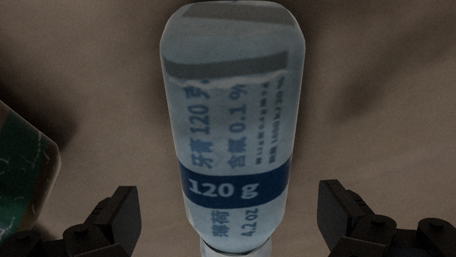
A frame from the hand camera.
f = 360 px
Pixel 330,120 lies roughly 66 millimeters from the fingertips.
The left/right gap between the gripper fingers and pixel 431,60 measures 96 millimeters to the right.
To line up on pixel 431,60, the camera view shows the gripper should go up.
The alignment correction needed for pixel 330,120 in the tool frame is 51 millimeters to the right and 29 millimeters up.
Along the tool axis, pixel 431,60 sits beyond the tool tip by 13 millimeters.
